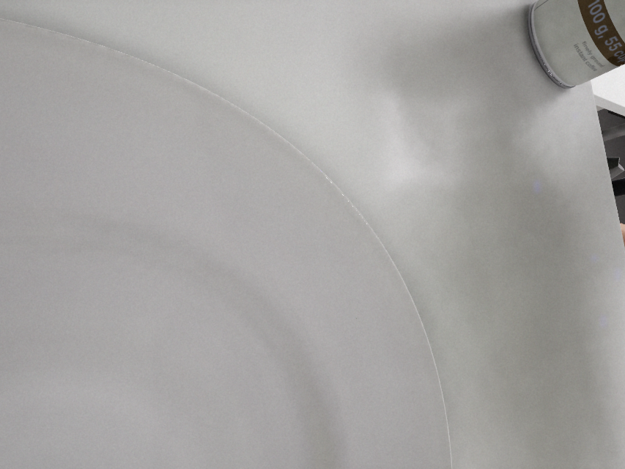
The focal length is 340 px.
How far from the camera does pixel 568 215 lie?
0.23 m

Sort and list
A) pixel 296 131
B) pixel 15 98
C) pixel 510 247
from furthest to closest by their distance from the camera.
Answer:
pixel 510 247
pixel 296 131
pixel 15 98

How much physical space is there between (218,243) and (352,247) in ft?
0.14

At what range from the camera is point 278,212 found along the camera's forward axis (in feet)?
0.35

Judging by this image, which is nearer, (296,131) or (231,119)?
(231,119)

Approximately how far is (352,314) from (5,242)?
0.10 metres

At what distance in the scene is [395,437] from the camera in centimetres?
11.4

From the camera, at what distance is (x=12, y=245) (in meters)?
0.08

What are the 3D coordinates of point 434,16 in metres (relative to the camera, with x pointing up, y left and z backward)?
(0.126, -0.070, -0.196)

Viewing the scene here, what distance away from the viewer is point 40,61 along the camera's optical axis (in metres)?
0.08

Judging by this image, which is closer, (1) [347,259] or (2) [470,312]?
(1) [347,259]

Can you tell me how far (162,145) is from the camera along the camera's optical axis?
0.306ft

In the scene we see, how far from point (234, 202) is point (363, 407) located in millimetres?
79

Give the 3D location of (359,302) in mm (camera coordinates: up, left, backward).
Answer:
(-23, -16, -115)

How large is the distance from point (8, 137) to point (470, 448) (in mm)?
204

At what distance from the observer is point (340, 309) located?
0.371 feet

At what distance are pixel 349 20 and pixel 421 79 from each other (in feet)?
0.16

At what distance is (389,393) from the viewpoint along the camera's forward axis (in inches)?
4.56

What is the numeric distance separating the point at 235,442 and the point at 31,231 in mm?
79

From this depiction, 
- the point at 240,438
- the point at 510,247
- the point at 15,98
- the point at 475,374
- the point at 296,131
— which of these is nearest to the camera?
the point at 15,98

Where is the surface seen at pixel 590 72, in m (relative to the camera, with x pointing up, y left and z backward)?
(0.115, -0.196, -0.238)

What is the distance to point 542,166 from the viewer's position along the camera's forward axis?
22.7 cm

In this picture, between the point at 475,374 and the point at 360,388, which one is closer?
the point at 360,388
